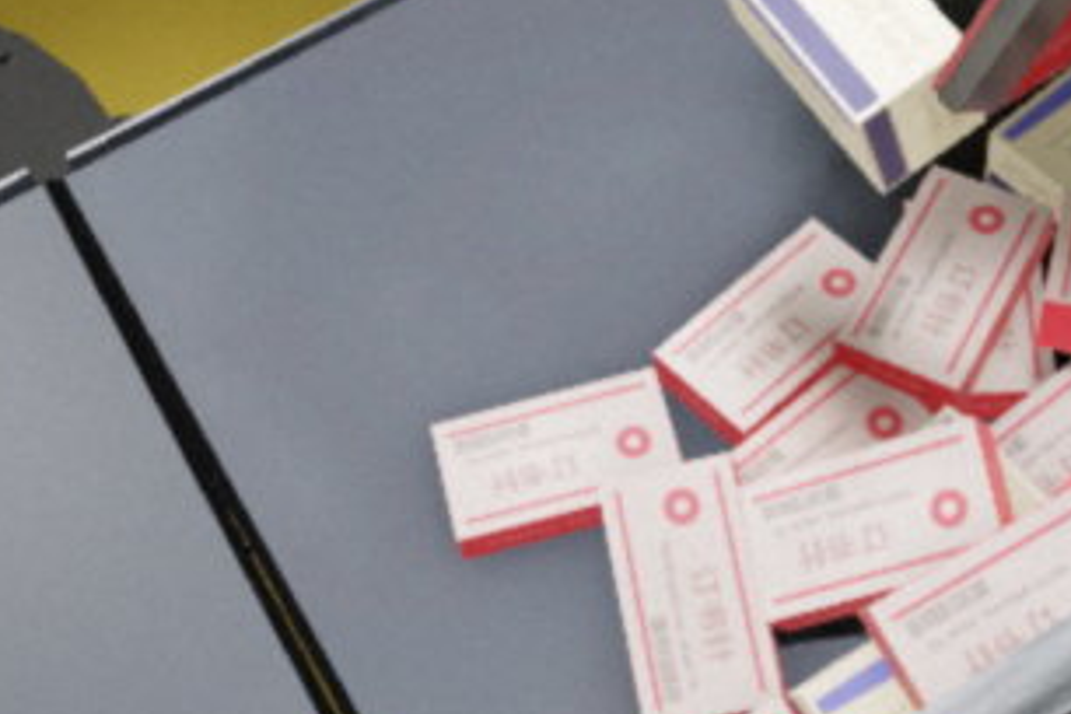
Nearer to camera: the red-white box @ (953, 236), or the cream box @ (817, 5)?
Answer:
the cream box
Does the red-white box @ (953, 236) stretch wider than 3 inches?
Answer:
nope
